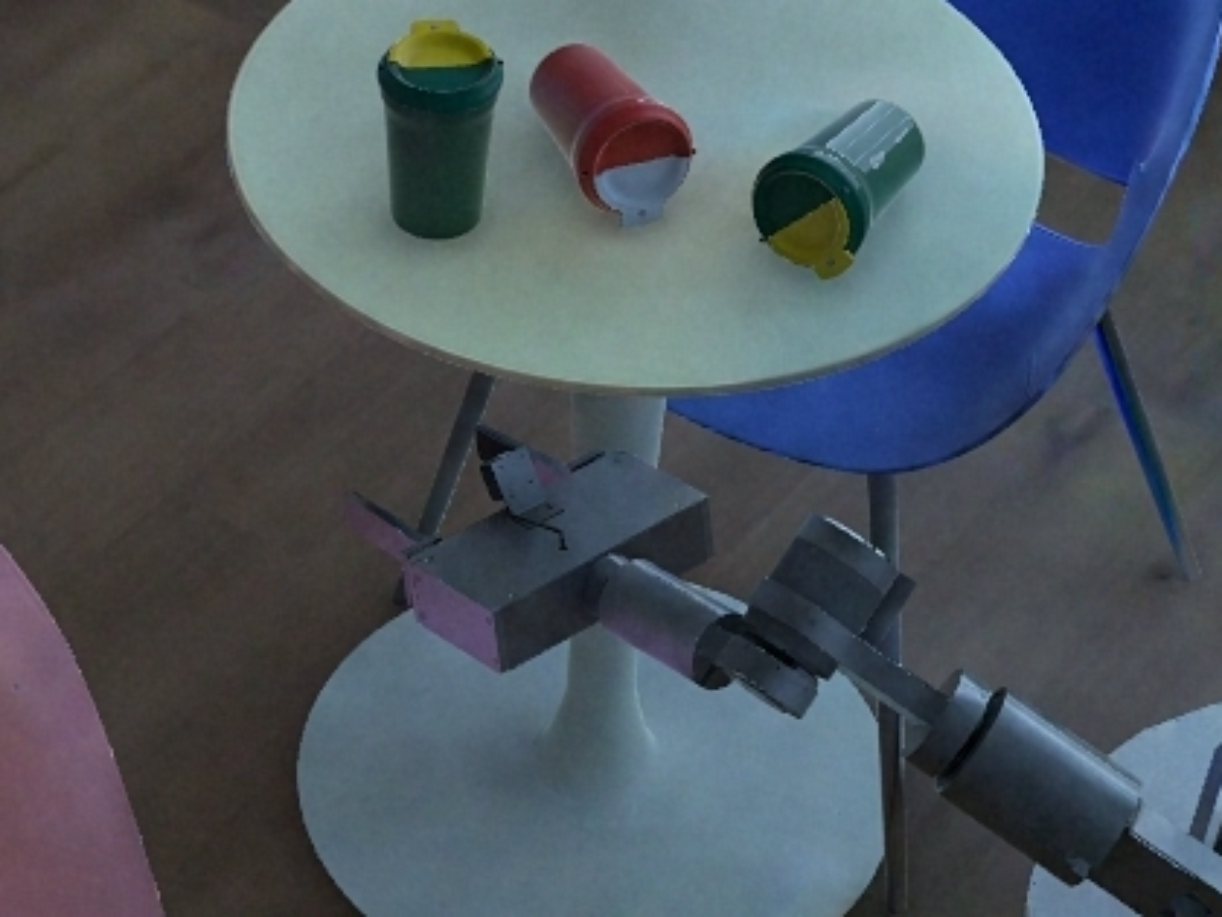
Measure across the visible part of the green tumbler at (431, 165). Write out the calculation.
Actual size ~ 7.2 cm
Endpoints: (386, 163), (488, 168)
Size in the image = sqrt((488 - 386)**2 + (168 - 163)**2) = 102 px
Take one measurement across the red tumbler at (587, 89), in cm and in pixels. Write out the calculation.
Actual size ~ 6.9 cm
Endpoints: (545, 127), (616, 64)
Size in the image = sqrt((616 - 545)**2 + (127 - 64)**2) = 95 px
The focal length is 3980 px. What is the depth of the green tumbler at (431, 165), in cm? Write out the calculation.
Distance from the camera = focal length * actual size / size in the image = 3980 * 7.2 / 102 = 280.9 cm
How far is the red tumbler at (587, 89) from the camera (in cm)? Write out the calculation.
Distance from the camera = focal length * actual size / size in the image = 3980 * 6.9 / 95 = 289.1 cm
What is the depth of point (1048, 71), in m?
3.32
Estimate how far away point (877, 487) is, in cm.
307.2
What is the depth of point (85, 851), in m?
2.72
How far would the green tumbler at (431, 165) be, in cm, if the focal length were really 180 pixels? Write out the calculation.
Distance from the camera = focal length * actual size / size in the image = 180 * 7.2 / 102 = 12.7 cm
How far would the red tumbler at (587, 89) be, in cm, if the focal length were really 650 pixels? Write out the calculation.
Distance from the camera = focal length * actual size / size in the image = 650 * 6.9 / 95 = 47.2 cm
